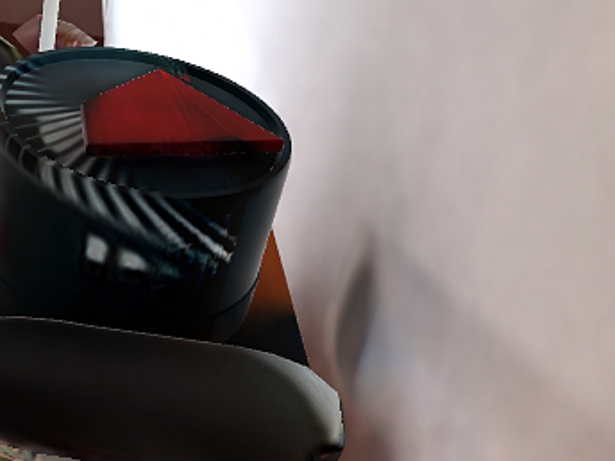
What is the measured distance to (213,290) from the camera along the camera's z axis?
42.7cm

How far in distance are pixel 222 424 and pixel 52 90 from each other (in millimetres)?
170

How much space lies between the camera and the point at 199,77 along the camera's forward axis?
1.604 ft

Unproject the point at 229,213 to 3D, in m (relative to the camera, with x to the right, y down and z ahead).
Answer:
(-0.030, -0.006, 0.406)

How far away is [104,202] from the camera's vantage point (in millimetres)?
385

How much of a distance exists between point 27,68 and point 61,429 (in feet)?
0.582

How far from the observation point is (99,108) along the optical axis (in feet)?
1.379

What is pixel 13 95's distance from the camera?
43.1 centimetres

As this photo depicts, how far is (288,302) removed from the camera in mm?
500

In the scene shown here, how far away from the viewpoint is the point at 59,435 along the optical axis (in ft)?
1.137

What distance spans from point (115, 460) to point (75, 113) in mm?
146

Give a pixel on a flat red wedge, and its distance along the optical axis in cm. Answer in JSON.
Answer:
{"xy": [143, 127], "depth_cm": 41.6}

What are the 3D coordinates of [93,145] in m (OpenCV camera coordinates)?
(-0.080, -0.032, 0.395)

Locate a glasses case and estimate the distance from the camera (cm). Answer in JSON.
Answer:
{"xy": [167, 385], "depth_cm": 35.7}

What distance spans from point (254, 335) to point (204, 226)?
0.286 feet

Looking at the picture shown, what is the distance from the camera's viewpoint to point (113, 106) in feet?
1.393
